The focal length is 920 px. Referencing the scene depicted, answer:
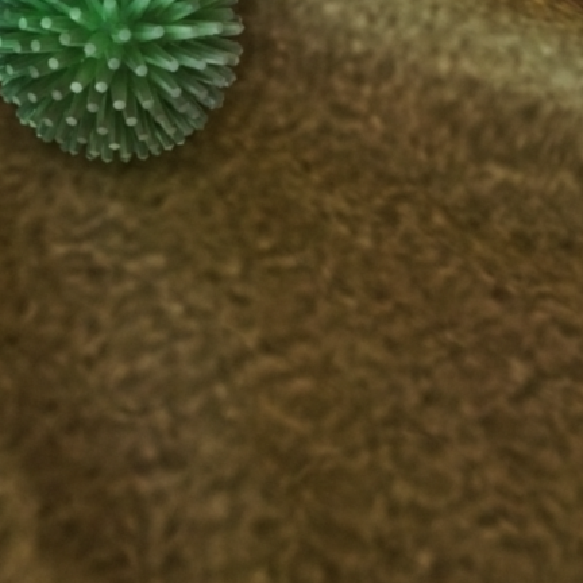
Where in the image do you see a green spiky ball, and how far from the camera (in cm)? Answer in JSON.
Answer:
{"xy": [64, 38], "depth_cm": 11.7}

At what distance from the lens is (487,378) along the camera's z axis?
0.145m

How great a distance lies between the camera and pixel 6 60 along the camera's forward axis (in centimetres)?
13.0

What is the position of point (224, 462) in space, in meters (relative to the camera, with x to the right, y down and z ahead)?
(-0.009, 0.022, 0.129)

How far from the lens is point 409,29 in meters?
0.155

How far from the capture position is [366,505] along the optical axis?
13.3 centimetres

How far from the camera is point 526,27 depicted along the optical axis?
15.6 cm

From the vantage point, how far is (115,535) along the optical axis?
0.404 ft

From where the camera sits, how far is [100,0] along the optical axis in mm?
120

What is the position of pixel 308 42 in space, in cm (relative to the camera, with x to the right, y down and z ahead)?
(0.3, -4.3, 15.6)

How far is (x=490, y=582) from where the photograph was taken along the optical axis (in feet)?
0.435
